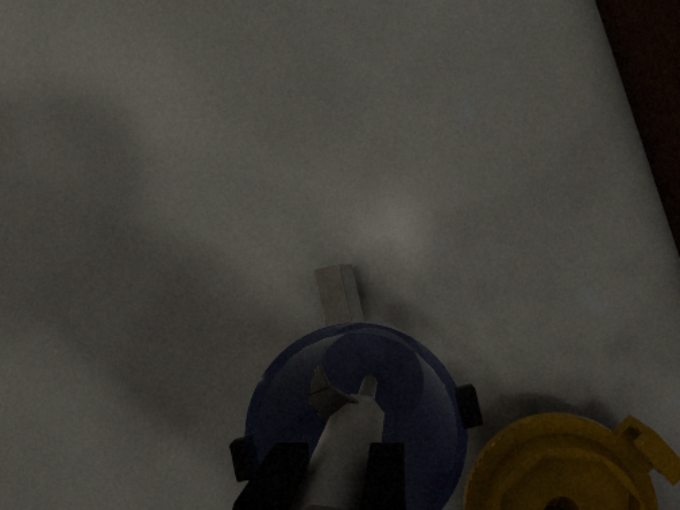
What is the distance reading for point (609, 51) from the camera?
0.120 m

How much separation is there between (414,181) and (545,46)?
88mm

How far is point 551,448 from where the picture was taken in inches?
3.79

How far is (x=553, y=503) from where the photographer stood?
0.356 ft

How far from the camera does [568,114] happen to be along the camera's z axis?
124 mm

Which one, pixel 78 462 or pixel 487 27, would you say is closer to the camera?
pixel 487 27

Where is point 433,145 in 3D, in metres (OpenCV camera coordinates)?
(0.048, -0.051, 0.139)

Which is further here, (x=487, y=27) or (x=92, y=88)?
(x=92, y=88)

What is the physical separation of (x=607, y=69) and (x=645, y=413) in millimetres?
157

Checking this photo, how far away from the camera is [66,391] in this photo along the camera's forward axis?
0.175 meters

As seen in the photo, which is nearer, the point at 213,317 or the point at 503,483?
the point at 503,483

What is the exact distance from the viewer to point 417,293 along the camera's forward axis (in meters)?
0.140

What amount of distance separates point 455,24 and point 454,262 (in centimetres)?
11.1

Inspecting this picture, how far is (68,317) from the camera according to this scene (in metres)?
0.176

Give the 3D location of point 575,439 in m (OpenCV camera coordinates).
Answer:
(0.085, 0.064, 0.097)

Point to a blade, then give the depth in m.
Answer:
[352,418], 0.077 m

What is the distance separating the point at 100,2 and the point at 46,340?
15.9 cm

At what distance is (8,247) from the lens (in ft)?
0.599
